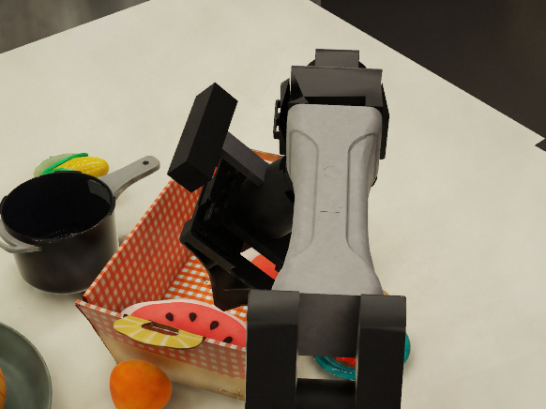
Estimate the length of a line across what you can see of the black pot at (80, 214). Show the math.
Real size ≈ 11.7 cm
Edge pixels: (20, 184), (118, 234)
Size in the image = √((118 − 20)² + (234 − 184)²) = 110 px
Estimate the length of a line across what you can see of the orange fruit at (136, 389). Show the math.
Real size ≈ 5.7 cm
Edge pixels: (109, 389), (171, 389)
Size in the image = 171 − 109 = 62 px
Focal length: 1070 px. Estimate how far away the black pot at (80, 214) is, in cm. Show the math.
Depth = focal length × real size / size in the image = 1070 × 11.7 / 110 = 113.8 cm
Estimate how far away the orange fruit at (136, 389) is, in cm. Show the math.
Depth = focal length × real size / size in the image = 1070 × 5.7 / 62 = 98.4 cm
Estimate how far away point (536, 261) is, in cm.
118.3
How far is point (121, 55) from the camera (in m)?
1.482
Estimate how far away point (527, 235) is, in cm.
121.5
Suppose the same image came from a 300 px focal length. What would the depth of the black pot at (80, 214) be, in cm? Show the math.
Depth = focal length × real size / size in the image = 300 × 11.7 / 110 = 31.9 cm
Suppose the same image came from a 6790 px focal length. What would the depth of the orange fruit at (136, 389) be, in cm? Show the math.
Depth = focal length × real size / size in the image = 6790 × 5.7 / 62 = 624.2 cm
